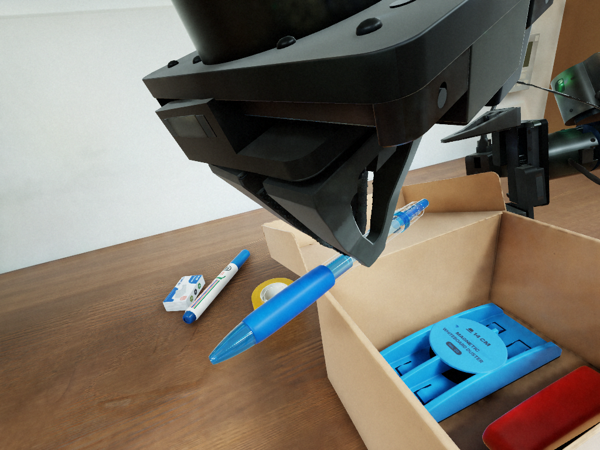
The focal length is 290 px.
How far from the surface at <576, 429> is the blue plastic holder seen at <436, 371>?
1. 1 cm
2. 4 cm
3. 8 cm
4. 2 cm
3
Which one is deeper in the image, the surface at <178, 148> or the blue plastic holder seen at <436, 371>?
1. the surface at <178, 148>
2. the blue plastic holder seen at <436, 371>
1
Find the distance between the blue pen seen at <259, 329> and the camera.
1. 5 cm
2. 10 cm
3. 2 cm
2
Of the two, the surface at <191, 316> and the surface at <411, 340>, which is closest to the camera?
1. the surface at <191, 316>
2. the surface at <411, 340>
2
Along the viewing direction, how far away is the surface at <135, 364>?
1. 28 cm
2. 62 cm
1
